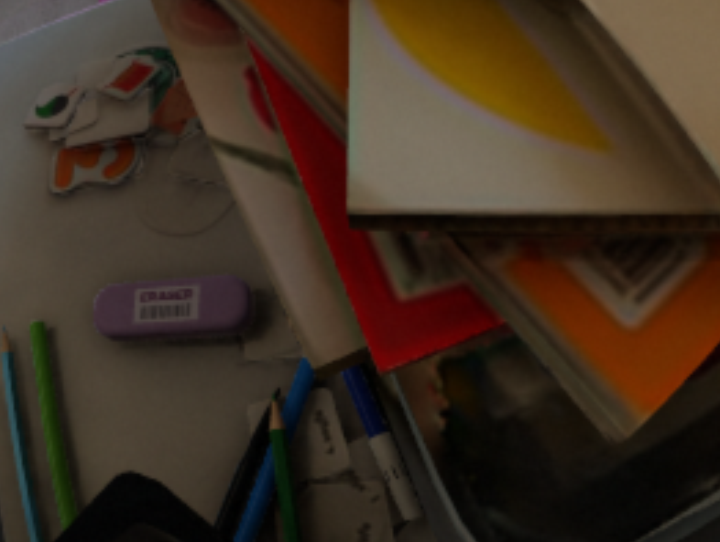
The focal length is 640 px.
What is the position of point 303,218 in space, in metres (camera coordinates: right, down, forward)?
(-0.011, -0.010, 0.126)

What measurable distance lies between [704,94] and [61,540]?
6.24 inches

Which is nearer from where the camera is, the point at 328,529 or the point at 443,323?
the point at 443,323

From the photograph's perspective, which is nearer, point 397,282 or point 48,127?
point 397,282

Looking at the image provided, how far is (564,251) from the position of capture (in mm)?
104

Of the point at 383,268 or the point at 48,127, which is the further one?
the point at 48,127

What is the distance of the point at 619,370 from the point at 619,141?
0.119 ft

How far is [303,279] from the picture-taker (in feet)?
0.396

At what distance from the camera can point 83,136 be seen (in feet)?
1.178

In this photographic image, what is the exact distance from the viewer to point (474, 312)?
110 mm

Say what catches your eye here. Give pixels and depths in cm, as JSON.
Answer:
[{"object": "light blue pencil", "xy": [26, 496], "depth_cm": 27.4}, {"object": "orange book", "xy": [564, 295], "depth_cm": 10.1}]

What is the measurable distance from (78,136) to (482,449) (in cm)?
32.7

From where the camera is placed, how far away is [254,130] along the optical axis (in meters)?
0.136

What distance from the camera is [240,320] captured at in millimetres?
296

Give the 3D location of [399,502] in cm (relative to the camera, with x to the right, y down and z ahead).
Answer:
(1.8, 9.9, 26.2)

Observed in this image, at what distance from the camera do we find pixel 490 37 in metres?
0.109

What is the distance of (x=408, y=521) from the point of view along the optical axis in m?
0.260
